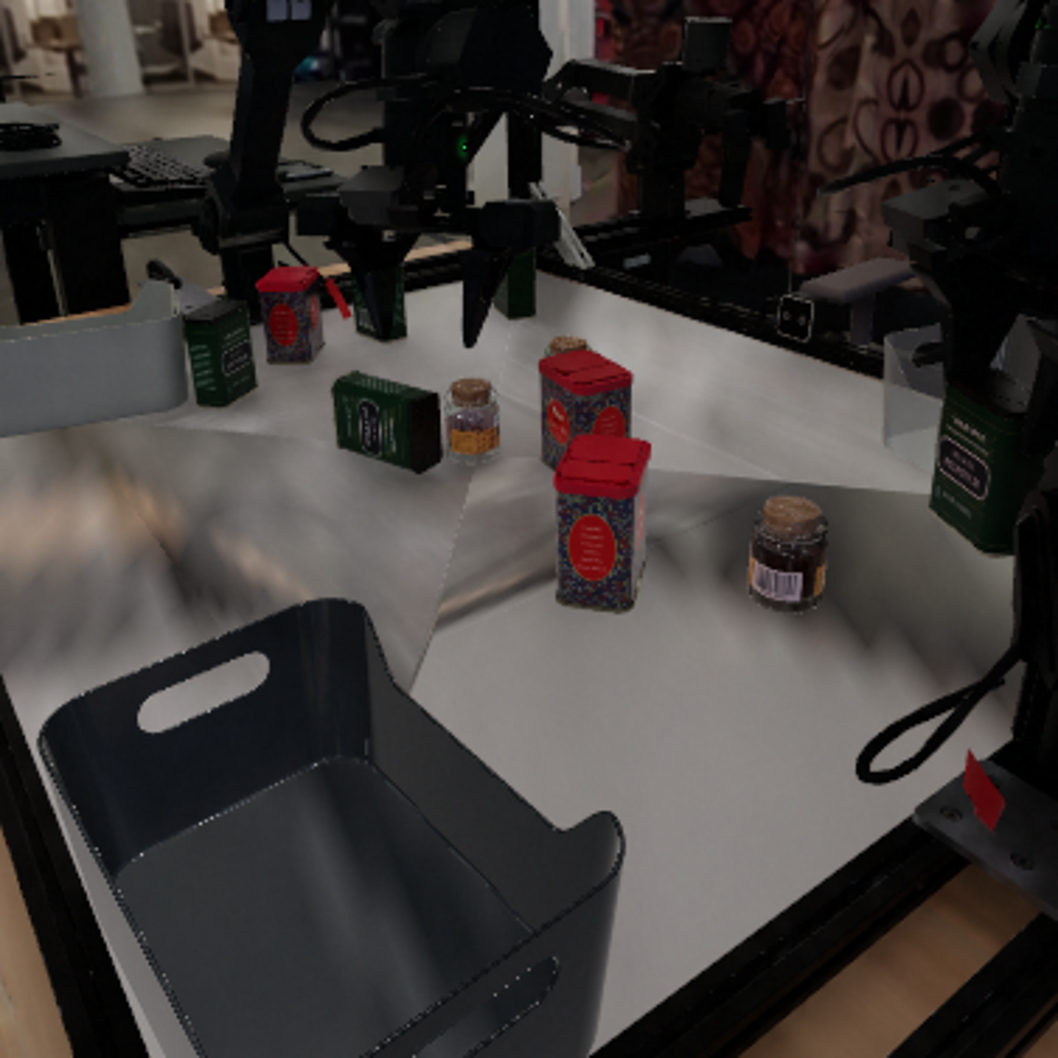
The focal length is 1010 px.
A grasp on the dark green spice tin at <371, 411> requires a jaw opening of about 61 mm.
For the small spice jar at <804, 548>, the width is 40 mm.
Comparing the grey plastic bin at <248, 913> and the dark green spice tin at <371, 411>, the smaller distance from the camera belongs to the grey plastic bin.
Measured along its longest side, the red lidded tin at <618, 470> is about 101 mm.
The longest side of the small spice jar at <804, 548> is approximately 65 mm.
